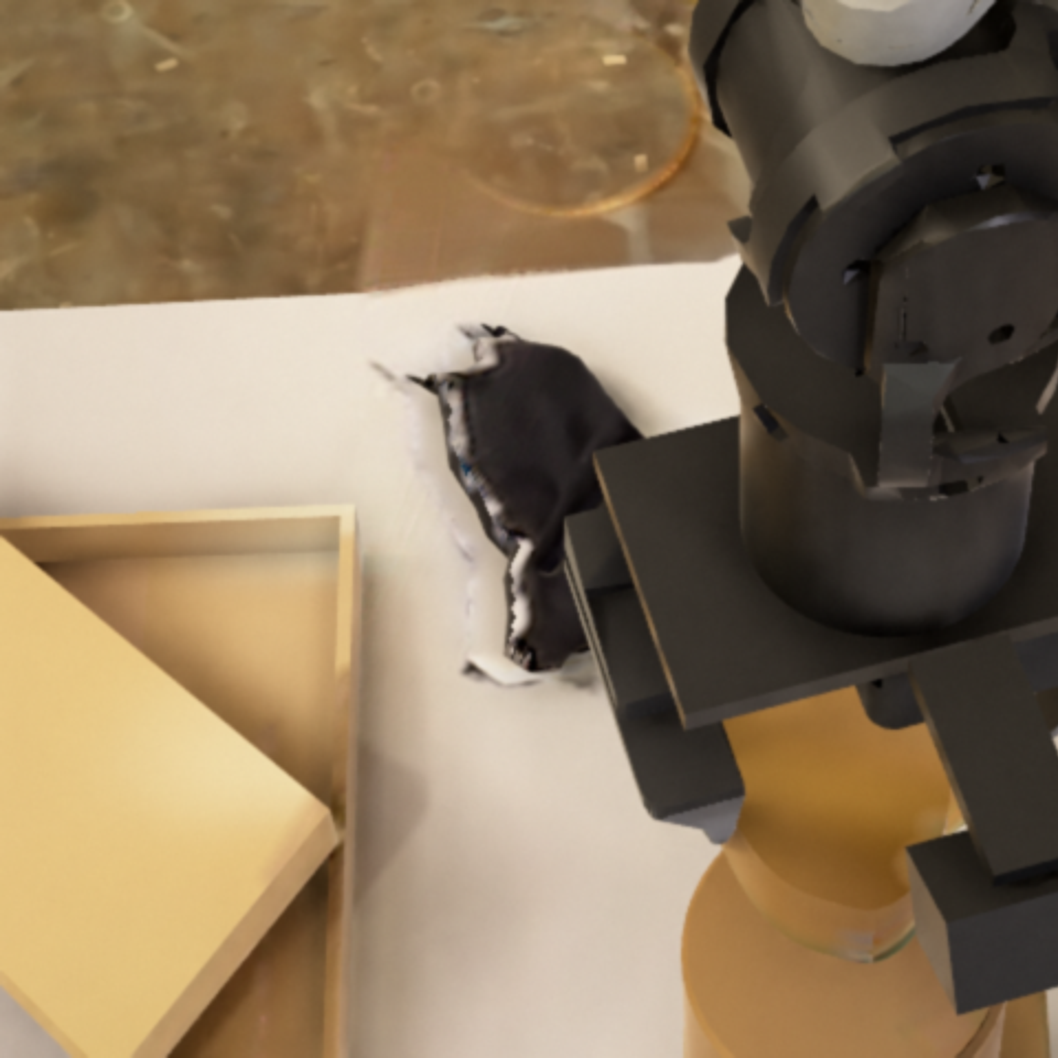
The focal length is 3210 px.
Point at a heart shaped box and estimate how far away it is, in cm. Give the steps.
Pixel: (781, 900)
Edge pixels: (734, 873), (909, 938)
Span in the image = sqrt((909 - 734)^2 + (938 - 873)^2) = 187 px
Real span: about 4.2 cm
Depth = focal length * real span / span in the image = 3210 * 4.2 / 187 = 72.1 cm
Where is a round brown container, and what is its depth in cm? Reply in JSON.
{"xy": [695, 1023], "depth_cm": 74.5}
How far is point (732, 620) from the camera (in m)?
0.627
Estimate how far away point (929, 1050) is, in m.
0.734
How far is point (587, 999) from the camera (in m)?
0.858
